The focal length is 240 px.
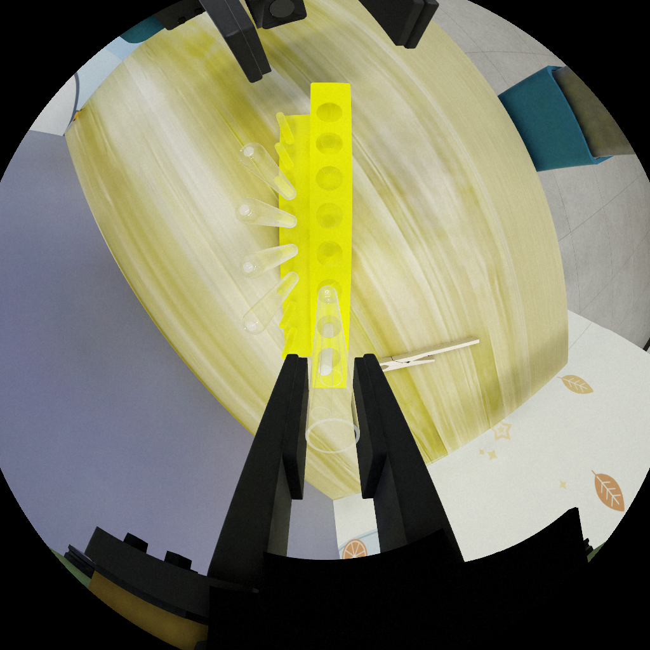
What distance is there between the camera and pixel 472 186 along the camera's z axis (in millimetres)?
241

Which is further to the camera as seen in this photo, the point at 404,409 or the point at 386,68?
the point at 404,409

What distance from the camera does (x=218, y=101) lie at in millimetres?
201

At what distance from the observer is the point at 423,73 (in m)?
0.18

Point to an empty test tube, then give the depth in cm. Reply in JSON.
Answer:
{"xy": [324, 405], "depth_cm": 6.4}

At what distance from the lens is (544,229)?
0.25 metres

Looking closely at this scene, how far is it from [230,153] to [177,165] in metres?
0.08

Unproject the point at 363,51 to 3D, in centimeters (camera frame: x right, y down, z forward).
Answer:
(5.1, -36.2, 17.2)

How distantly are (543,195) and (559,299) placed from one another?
18.5 centimetres

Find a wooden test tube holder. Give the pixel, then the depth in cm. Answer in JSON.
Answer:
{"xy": [386, 364], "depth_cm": 31.8}

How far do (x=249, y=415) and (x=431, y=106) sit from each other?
529mm

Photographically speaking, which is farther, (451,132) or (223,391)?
(223,391)

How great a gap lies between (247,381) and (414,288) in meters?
0.27

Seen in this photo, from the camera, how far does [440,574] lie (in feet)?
0.03

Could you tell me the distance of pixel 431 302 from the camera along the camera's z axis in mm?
299

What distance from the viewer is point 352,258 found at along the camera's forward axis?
281 mm

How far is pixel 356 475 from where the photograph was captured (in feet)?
1.41

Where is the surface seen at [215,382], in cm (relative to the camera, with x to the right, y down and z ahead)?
(-17.0, 8.9, 34.7)
